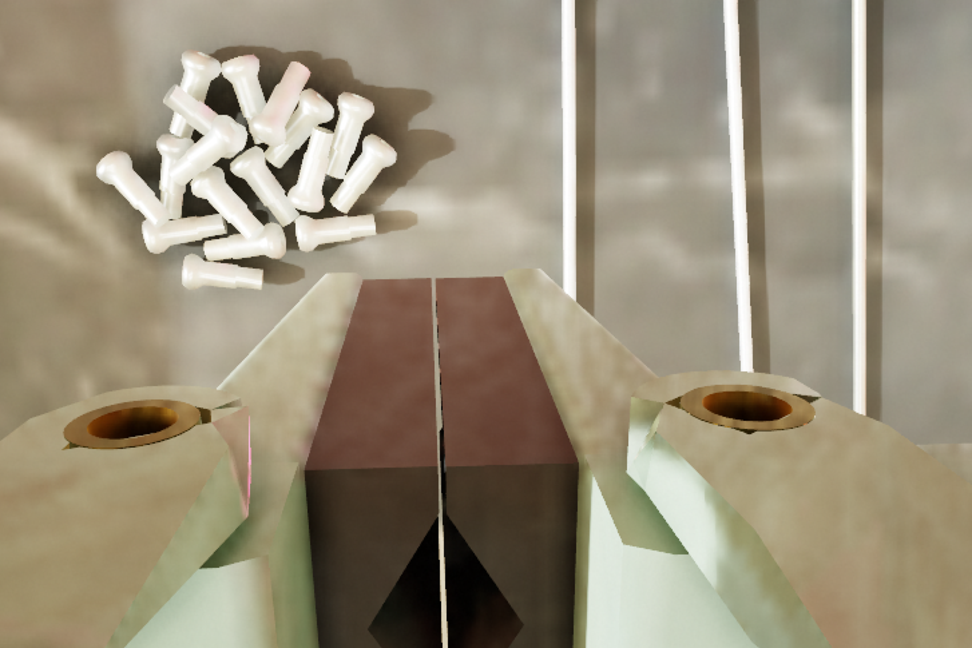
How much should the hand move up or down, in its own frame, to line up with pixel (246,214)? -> up: 1.0 cm
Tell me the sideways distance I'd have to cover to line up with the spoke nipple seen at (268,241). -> left: 2.8 cm
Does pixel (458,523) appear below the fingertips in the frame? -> yes
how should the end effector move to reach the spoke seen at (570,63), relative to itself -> right: 2.3 cm, up: 3.4 cm and forward: 5.9 cm
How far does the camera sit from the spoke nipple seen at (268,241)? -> 14.6 cm
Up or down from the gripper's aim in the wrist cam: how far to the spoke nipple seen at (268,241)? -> up: 0.5 cm
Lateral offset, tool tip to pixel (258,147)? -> left: 2.9 cm
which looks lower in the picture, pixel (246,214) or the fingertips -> the fingertips
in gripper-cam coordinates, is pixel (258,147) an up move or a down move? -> up
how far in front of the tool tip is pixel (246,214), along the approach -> 5.5 cm
